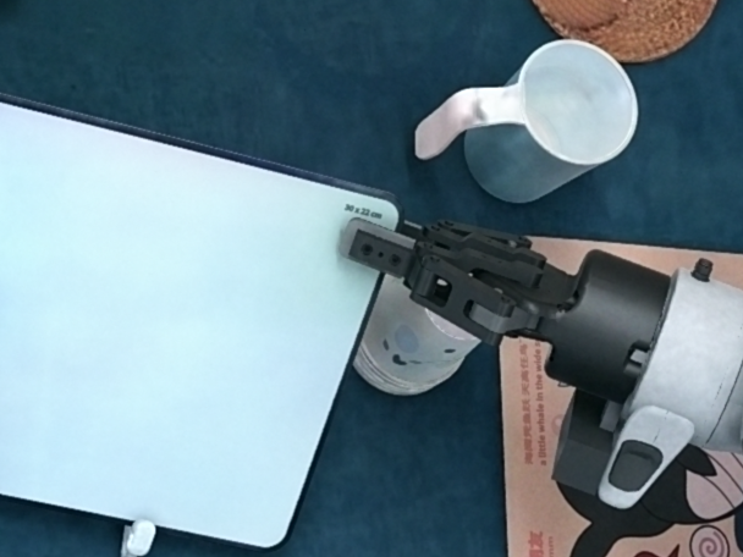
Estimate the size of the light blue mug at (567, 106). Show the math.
True span ≈ 11.6 cm
Edges: (466, 162), (626, 75)
Span in the image = √((626 − 466)² + (162 − 75)²) = 182 px
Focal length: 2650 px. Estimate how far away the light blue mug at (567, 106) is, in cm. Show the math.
Distance from the camera = focal length × true span / span in the image = 2650 × 11.6 / 182 = 168.9 cm
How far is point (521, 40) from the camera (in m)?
1.676
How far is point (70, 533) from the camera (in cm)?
147.8
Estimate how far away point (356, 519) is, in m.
1.547
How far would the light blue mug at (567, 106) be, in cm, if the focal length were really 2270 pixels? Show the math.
Distance from the camera = focal length × true span / span in the image = 2270 × 11.6 / 182 = 144.7 cm
